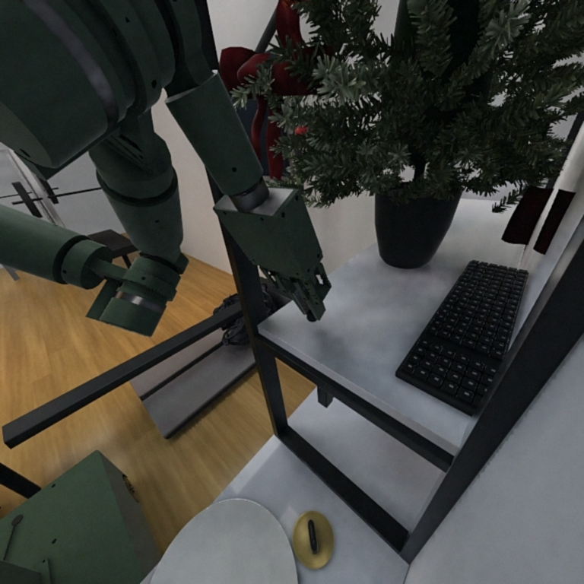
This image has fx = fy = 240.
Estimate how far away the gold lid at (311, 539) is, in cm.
49.8
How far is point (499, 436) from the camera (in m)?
0.20
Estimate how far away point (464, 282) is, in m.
0.47
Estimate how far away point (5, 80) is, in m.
0.09
